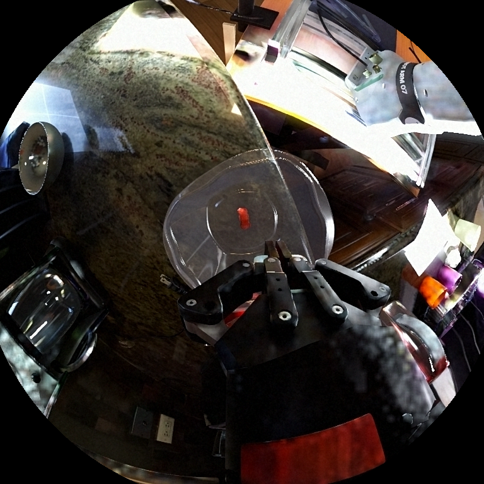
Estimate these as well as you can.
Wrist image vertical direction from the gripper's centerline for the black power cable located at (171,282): down
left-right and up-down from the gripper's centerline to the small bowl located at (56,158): 30 cm to the left, 13 cm up
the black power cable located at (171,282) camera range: 28 cm
